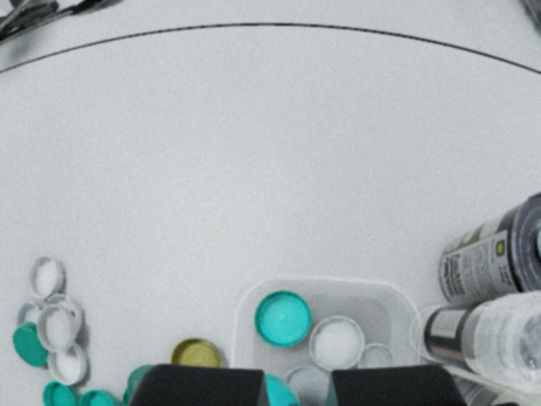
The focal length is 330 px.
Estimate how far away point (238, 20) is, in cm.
30.2
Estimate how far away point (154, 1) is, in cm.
31.0
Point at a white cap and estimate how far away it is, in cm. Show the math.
Pixel: (328, 341)
Edges: (309, 343), (364, 343)
Size in the image = 364 - 309 = 55 px
Actual size ~ 4.0 cm
Distance = focal length * actual size / size in the image = 330 * 4.0 / 55 = 24.0 cm
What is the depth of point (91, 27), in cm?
30.3
